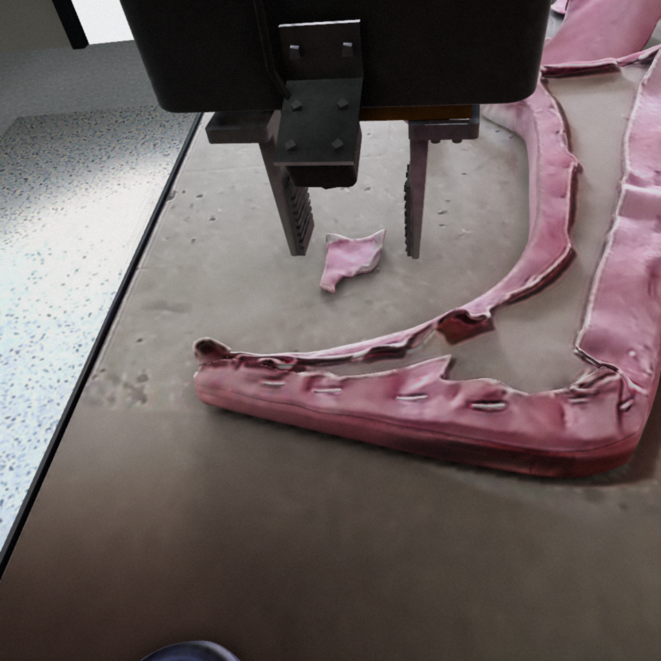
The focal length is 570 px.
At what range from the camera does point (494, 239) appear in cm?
28.5

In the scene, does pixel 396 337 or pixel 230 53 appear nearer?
pixel 230 53

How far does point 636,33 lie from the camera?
37.3 cm

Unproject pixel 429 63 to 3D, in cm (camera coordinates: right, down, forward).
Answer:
(3.3, -8.9, 18.9)

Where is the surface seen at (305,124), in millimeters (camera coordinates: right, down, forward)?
(-8, -69, 190)

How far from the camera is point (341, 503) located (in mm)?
199

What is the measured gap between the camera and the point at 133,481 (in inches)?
8.44

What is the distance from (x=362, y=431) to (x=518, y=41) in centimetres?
13.9

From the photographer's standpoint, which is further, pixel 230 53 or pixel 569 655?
pixel 230 53

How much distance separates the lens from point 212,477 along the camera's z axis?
0.693 ft

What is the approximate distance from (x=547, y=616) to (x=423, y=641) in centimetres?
3.8

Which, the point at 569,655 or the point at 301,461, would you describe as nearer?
the point at 569,655

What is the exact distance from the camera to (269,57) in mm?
188

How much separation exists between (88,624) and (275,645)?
6.2 cm

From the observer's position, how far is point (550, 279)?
0.750ft

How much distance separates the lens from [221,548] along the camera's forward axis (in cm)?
19.3

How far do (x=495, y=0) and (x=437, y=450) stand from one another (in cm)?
14.5
